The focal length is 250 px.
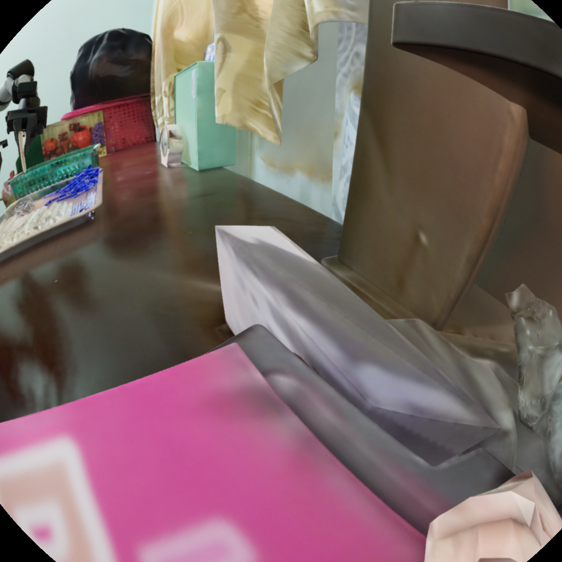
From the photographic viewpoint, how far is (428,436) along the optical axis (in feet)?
0.22

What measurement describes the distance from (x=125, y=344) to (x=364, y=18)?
33.4 cm

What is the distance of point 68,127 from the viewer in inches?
26.22

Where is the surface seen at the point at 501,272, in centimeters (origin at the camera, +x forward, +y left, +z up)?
(15.6, -18.6, 0.7)

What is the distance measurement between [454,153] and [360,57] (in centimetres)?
23.6

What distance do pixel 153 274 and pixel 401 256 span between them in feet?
0.67

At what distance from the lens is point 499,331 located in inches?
4.94

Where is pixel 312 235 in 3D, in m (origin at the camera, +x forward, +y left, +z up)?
(0.284, -0.036, 0.052)

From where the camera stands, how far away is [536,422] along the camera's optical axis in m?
0.06

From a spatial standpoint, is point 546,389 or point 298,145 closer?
point 546,389

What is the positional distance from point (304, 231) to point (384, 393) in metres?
0.24

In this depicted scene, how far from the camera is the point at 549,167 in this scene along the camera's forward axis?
0.307 ft

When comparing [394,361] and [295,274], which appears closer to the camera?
[394,361]

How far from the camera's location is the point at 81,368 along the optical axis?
130 millimetres

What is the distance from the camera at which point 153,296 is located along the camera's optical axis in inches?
7.57

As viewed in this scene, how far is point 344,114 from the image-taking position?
271mm

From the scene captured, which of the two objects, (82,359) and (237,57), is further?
(237,57)
